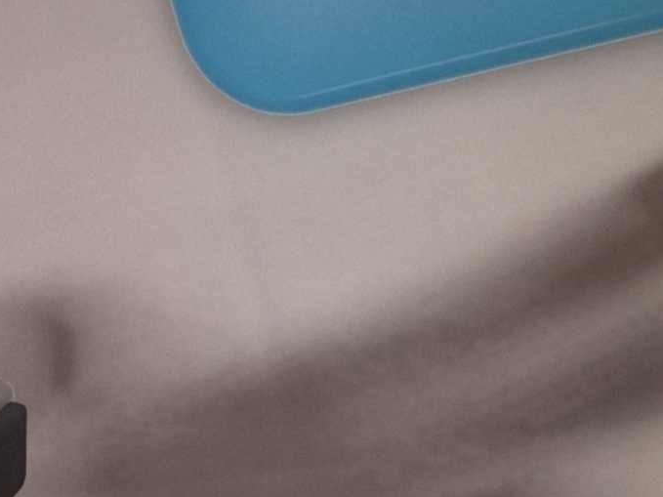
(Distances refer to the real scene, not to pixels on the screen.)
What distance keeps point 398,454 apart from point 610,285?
6.9cm

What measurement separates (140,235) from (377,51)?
0.074 m

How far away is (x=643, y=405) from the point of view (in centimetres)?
18.8

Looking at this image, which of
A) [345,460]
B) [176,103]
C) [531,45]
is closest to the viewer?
[531,45]

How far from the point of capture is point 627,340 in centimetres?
18.2

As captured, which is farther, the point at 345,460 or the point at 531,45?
the point at 345,460

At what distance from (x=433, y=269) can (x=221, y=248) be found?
0.051 m

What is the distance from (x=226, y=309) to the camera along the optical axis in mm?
186

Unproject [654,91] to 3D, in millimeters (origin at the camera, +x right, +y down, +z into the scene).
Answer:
(68, -33, 161)

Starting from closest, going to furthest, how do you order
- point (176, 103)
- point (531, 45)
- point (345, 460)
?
point (531, 45) < point (176, 103) < point (345, 460)

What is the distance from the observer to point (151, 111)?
0.169 m

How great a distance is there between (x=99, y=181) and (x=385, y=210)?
0.069 meters

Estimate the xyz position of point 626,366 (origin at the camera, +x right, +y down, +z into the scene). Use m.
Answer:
(0.071, 0.029, 0.185)

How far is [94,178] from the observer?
17.6 cm

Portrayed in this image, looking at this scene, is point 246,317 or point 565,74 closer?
point 565,74

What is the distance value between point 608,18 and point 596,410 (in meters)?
0.097

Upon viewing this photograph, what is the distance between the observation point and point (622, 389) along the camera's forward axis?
0.187 meters

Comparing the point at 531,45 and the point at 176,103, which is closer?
the point at 531,45

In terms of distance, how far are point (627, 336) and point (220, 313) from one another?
99mm

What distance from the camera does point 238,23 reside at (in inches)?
5.80

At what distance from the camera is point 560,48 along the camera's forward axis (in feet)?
0.483

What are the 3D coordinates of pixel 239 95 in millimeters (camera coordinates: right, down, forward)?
(-19, -32, 153)

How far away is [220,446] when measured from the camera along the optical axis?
20.1 cm
